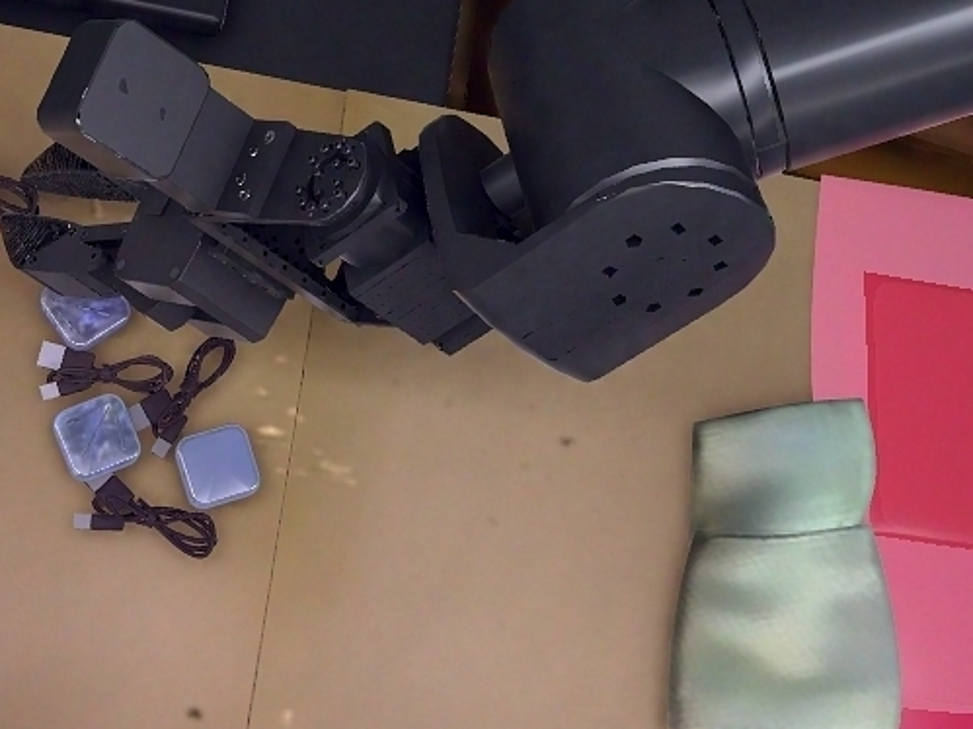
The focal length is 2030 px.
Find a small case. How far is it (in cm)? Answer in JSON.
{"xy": [215, 480], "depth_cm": 97.2}
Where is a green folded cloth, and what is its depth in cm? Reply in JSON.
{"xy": [786, 579], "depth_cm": 100.4}
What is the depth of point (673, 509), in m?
1.023
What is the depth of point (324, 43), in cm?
141.1
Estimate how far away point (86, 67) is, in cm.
71.5
